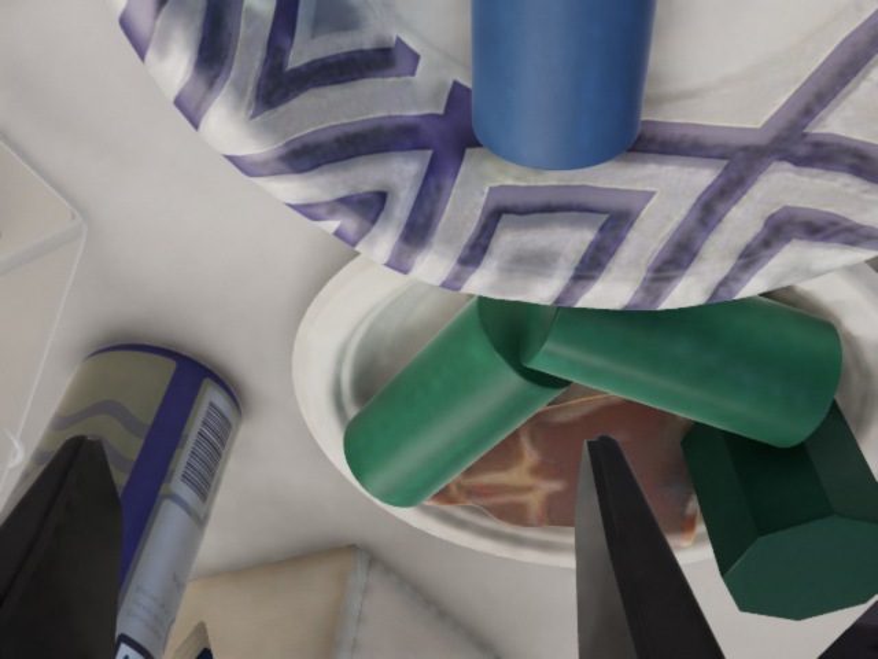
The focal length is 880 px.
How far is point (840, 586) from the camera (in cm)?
19.6
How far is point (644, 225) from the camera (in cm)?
15.8
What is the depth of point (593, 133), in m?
0.14
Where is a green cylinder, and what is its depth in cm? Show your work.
Position in the image: (454, 402)
Edges: (414, 356), (489, 450)
Apparent span = √((489 - 414)² + (450 - 356)²) = 120 px
Actual span ≈ 2.8 cm
Distance from the camera = focal length × actual span / apparent span = 880 × 2.8 / 120 = 20.5 cm
